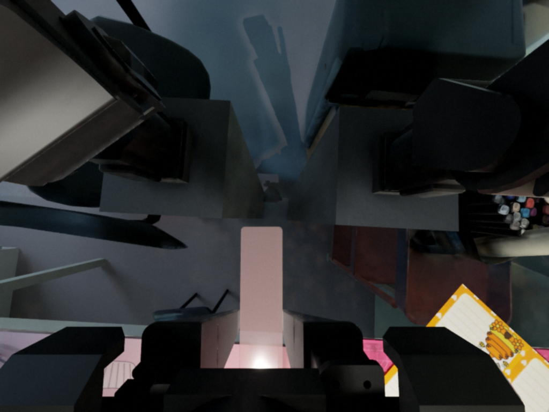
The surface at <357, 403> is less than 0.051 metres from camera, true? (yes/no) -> No.
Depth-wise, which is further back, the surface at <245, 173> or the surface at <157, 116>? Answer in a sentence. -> It would be the surface at <245, 173>.
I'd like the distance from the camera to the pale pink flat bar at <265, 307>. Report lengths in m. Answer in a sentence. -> I'd say 0.153 metres.
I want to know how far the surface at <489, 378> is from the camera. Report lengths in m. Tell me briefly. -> Maybe 0.064 metres.
